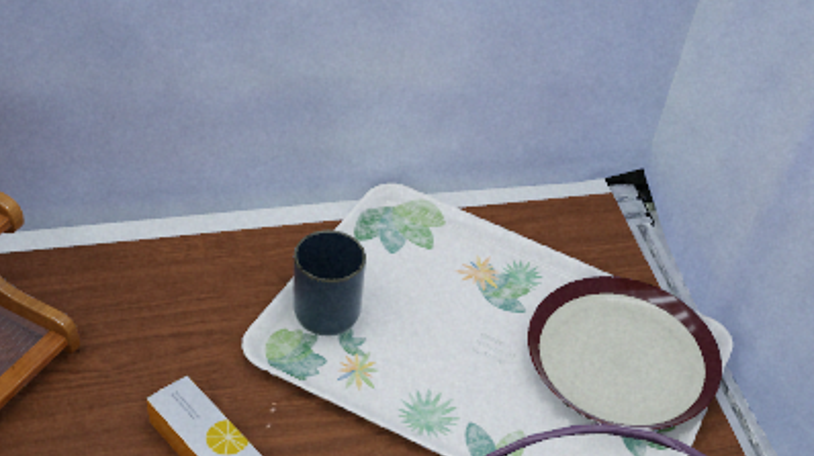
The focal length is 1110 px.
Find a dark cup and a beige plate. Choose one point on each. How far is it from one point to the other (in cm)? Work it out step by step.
Dark cup: pixel (313, 299), depth: about 107.9 cm
Beige plate: pixel (635, 377), depth: about 114.3 cm
Offset in the image plane: about 33.0 cm
Depth offset = 114.3 - 107.9 = 6.4 cm
Distance = sqrt(offset in the image plane^2 + depth offset^2) = sqrt(33.0^2 + 6.4^2) = 33.6 cm
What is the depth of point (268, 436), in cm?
104.1
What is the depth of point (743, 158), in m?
1.150
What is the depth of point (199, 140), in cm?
115.9
